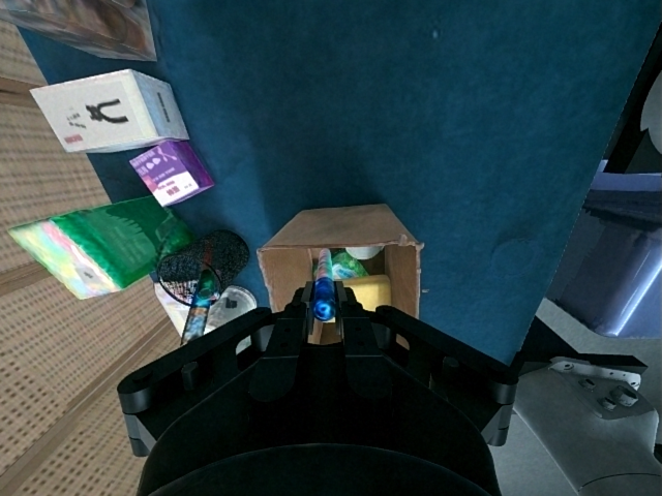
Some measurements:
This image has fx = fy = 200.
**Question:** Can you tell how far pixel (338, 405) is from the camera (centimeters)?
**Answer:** 5.8 centimetres

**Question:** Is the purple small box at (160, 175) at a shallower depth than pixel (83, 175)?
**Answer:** Yes

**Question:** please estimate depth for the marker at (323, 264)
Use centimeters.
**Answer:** 20.7 centimetres

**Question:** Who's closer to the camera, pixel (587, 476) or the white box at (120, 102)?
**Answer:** The white box at (120, 102)

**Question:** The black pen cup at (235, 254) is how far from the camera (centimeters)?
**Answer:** 31.1 centimetres

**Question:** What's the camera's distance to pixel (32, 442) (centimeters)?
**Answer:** 62.9 centimetres

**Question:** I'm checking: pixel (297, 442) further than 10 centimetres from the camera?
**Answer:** No

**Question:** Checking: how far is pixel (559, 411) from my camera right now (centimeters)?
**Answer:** 34.1 centimetres

